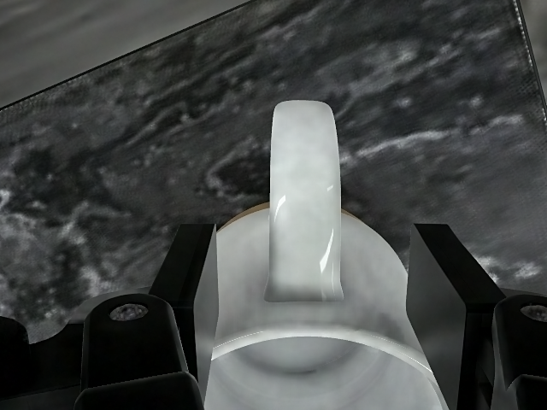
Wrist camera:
<question>Which is nearest the camera out of pixel (255, 401) and pixel (77, 334)?</question>
<answer>Pixel (77, 334).</answer>
<question>Pixel (187, 268) and pixel (472, 62): how much farther off is the second one (millimeters)?</question>
<answer>120 millimetres.</answer>
<question>quick check: pixel (103, 128) or pixel (294, 216) closer to cam?</question>
<answer>Pixel (294, 216).</answer>
<question>what depth is pixel (56, 79) at
Give it in millimeters.</question>
<answer>1180 millimetres.</answer>
